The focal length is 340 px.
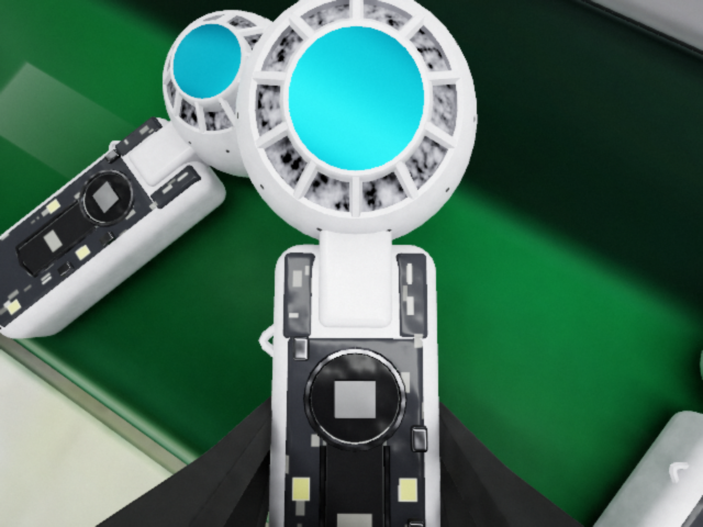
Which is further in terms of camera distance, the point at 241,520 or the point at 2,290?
the point at 2,290

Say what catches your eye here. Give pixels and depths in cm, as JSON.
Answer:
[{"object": "white handheld fan", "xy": [392, 78], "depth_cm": 6.8}]

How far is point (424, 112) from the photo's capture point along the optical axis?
0.229ft

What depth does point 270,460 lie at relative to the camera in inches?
3.49

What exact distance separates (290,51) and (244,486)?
0.094 meters

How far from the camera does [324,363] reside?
0.279 feet

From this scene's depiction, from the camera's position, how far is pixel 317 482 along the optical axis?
0.083 m

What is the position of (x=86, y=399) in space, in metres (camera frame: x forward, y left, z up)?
(0.159, 0.123, -0.063)

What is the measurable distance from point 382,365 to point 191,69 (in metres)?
0.123

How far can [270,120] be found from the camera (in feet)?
0.255

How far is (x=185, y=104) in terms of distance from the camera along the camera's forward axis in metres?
0.133

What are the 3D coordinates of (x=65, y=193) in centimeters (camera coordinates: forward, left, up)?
(14.8, 12.4, 3.0)

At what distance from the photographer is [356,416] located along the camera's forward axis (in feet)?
0.276

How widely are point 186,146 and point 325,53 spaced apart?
0.098 meters

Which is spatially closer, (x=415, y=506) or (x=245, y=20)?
(x=415, y=506)

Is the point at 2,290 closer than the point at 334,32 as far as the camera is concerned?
No

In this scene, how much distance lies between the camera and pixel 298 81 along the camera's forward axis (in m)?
0.069

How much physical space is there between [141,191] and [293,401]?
4.55 inches
